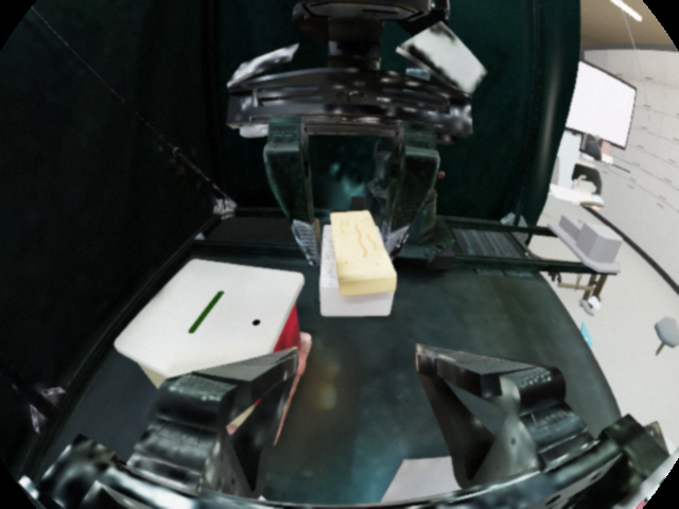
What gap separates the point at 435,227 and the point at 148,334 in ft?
1.567

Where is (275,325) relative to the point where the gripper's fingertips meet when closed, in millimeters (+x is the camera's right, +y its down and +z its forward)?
(-60, 13, 95)

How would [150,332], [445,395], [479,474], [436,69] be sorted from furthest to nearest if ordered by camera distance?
[150,332]
[436,69]
[445,395]
[479,474]

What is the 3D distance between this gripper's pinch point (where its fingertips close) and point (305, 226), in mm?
73

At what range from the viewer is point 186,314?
22.1cm

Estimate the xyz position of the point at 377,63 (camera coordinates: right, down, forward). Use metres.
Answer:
(0.020, -0.103, 0.120)

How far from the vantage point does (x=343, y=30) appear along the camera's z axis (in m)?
0.105

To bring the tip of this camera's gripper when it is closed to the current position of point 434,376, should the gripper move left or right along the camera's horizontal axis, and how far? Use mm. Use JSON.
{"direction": "right", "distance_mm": 28}

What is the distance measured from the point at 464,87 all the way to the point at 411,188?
0.247 feet

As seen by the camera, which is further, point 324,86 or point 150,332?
point 150,332

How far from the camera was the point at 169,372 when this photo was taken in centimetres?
16.7

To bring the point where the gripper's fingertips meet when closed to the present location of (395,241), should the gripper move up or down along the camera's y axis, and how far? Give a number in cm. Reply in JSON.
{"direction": "up", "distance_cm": 5.3}

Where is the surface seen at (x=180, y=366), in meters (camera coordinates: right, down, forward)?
(-0.122, 0.086, 0.173)

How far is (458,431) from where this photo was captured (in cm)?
7.7

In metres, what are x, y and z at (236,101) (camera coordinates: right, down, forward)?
(-0.063, -0.093, 0.139)

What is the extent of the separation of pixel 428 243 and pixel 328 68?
368 millimetres

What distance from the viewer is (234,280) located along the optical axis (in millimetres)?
267

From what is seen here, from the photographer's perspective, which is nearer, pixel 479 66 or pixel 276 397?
pixel 276 397

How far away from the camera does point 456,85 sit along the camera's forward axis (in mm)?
129

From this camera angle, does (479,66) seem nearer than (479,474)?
No

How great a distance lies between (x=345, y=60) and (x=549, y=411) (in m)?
0.169

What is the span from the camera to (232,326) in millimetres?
213

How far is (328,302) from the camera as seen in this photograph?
0.434ft

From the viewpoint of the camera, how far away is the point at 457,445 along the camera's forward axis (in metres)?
0.073

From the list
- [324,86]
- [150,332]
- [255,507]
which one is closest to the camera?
[255,507]

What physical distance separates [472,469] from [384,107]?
177 mm

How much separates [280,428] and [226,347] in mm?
114
